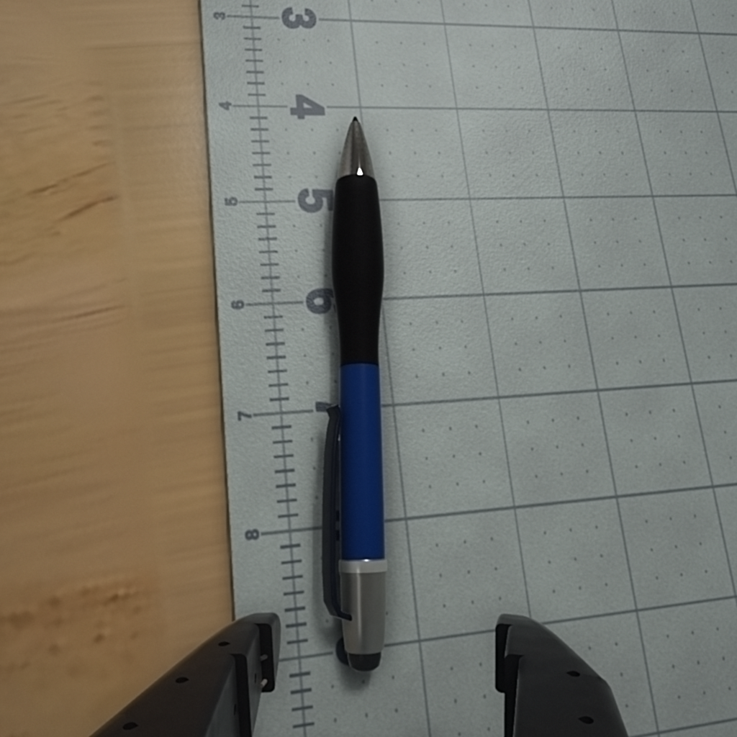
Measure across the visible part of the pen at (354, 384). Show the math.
Real size ≈ 12.1 cm
Edge pixels: (354, 116), (354, 670)
Apparent size = 670 − 116 = 554 px
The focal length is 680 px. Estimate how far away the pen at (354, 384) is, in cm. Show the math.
Depth = focal length × real size ÷ apparent size = 680 × 12.1 ÷ 554 = 14.9 cm
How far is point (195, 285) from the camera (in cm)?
15.7
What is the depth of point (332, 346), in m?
0.156
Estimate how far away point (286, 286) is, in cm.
15.8
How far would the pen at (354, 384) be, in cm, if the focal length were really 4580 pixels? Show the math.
Depth = focal length × real size ÷ apparent size = 4580 × 12.1 ÷ 554 = 100.0 cm
